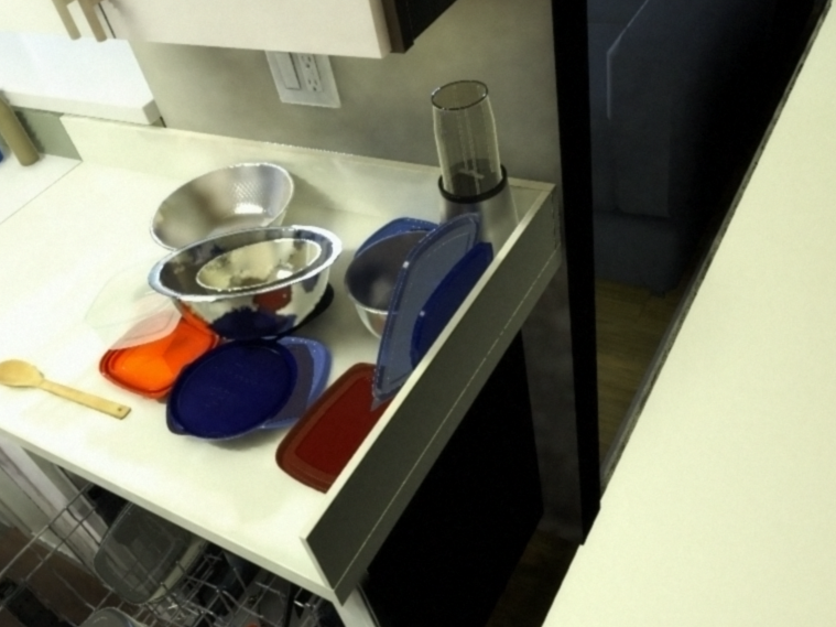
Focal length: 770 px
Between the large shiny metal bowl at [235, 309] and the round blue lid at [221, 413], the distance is 14.5 cm.
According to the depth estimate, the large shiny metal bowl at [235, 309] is 104.1 cm from the camera.
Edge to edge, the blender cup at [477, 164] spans 7.9 cm.
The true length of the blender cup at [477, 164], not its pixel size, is 15.8 cm.
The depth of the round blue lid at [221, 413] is 105.7 cm.
